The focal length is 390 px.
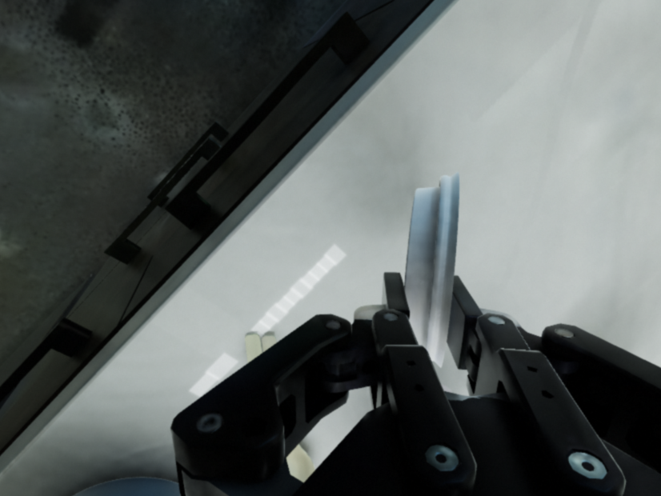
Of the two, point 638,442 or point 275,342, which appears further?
point 275,342

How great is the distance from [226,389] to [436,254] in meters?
0.092

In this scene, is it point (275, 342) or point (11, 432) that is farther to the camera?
point (11, 432)

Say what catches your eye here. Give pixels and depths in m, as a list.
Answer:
- white lid (429, 296): 0.155 m

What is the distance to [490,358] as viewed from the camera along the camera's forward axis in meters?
0.106

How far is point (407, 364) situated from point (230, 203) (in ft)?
0.752

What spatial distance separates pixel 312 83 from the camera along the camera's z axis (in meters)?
0.424

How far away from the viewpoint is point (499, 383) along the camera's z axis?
3.87 inches

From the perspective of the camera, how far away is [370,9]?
0.476m

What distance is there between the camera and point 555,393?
84mm

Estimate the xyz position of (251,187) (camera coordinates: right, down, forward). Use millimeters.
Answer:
(-55, -43, 279)

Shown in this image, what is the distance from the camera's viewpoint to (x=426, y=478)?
0.065 m

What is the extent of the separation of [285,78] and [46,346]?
31.2 centimetres

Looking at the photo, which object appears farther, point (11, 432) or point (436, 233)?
point (11, 432)

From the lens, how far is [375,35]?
0.320m

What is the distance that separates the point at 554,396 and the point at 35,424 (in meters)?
0.340

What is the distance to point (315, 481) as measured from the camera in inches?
2.82

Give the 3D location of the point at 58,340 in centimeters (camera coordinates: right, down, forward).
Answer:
(-24.1, 8.2, 35.4)
